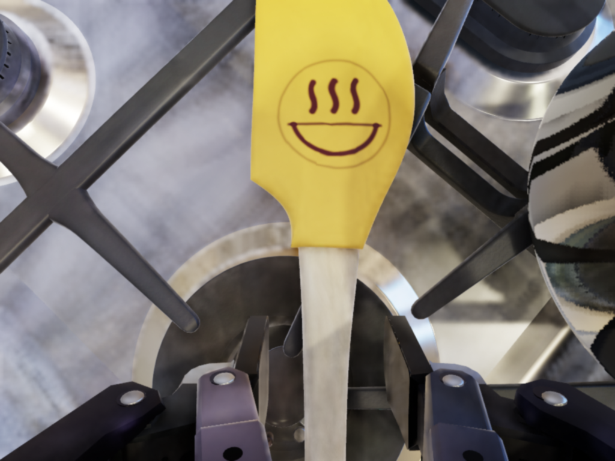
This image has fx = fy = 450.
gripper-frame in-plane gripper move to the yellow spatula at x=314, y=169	Left 0 inches and up 2 inches.
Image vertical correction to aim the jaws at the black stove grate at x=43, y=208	Up.
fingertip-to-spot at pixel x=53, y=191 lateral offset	Left 4 inches.
